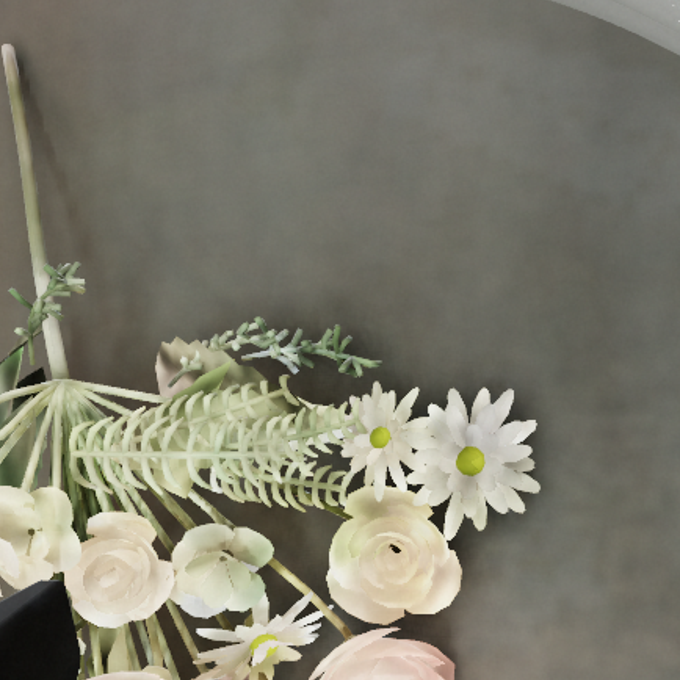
I'm trying to figure out how much farther back the point at (13,364) is than the point at (159,604). Any idea? Report lengths in centimeters. Leave out the unit.
Answer:
6.6
Along the camera's depth axis, how much farther is the point at (60,217) than the point at (281,321)? Report lengths in centimeters. Leave out the unit.
Answer:
9.1
The point at (462,340) or the point at (2,170): which one is farther away from the camera?
Answer:
point at (2,170)
Camera distance of the point at (538,138)? Report lengths in centimeters. Leave out the unit.
Answer:
20.8
